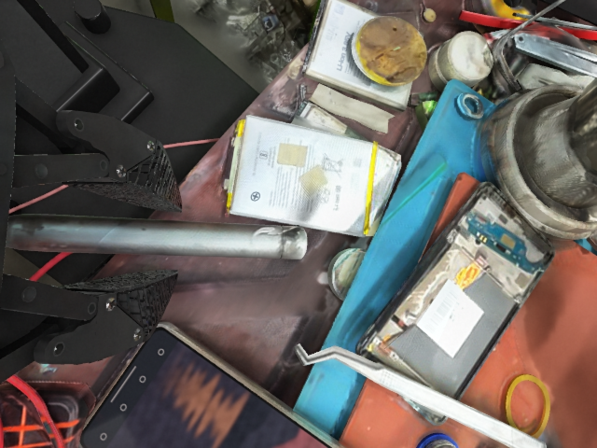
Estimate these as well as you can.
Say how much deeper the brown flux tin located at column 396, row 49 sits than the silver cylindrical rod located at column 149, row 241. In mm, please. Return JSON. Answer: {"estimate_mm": 47}
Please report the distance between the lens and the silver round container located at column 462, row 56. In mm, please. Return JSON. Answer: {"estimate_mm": 231}
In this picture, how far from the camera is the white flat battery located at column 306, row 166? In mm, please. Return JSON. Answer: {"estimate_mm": 214}
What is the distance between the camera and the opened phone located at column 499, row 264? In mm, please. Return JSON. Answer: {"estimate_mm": 205}
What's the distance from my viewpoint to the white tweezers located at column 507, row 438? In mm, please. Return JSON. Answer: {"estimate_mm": 187}
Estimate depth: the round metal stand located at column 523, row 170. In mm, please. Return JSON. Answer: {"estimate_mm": 209}
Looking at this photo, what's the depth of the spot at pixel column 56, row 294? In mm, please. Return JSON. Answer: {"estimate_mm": 95}
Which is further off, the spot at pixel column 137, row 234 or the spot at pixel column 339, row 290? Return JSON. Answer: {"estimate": "spot at pixel column 339, row 290"}
